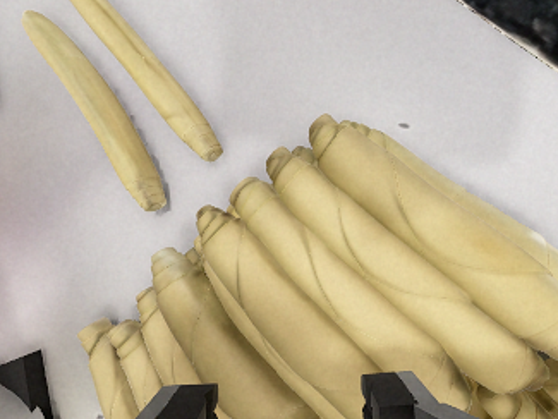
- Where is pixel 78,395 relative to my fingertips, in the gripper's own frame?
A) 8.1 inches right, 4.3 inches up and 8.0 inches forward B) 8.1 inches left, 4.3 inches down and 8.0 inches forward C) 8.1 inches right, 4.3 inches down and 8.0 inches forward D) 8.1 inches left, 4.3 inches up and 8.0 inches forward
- B
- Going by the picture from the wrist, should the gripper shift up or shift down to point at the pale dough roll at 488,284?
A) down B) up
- B
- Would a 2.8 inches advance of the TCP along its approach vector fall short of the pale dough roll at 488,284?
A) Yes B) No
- B
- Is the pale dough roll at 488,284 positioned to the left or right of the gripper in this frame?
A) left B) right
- B
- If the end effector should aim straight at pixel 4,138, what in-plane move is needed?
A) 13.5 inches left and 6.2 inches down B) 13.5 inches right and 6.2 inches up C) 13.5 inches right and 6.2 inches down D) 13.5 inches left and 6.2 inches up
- D
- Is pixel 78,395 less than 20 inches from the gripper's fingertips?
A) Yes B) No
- A
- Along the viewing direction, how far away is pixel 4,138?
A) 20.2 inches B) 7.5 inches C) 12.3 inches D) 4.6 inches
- C
